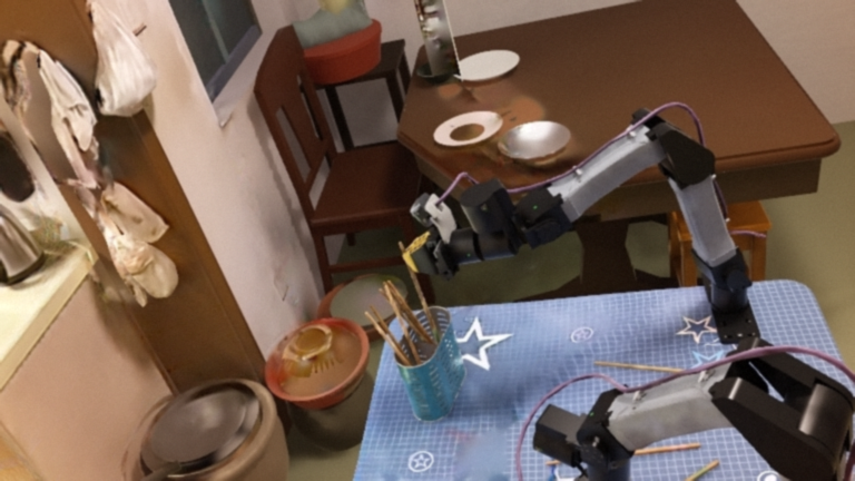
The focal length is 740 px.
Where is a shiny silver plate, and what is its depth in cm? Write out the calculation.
Pixel: (530, 137)
Edges: (497, 145), (569, 135)
Size in the image = sqrt((569 - 497)**2 + (145 - 135)**2) = 73 px
Physical size ~ 19.7 cm
Depth = focal length * physical size / size in the image = 740 * 19.7 / 73 = 199.7 cm
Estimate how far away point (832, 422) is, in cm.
71.1
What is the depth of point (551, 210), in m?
1.146
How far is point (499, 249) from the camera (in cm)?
116.5
